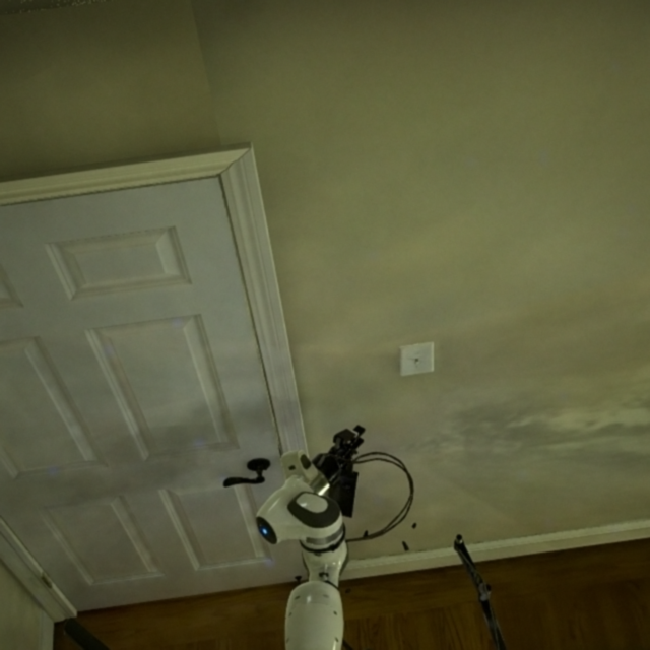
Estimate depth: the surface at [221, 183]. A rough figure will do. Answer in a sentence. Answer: The camera's distance to the surface at [221, 183] comes out to 6 feet.
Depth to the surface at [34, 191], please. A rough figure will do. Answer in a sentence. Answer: Looking through the camera, the surface at [34, 191] is about 6 feet away.
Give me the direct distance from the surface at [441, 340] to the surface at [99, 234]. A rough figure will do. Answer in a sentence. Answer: The straight-line distance between the surface at [441, 340] and the surface at [99, 234] is 3 feet.
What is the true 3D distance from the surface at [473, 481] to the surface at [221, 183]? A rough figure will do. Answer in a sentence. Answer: Measured in 3D, the distance from the surface at [473, 481] to the surface at [221, 183] is 5 feet.
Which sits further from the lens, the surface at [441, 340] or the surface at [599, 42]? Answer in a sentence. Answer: Between the surface at [599, 42] and the surface at [441, 340], the one lying at greater depth is the surface at [441, 340].
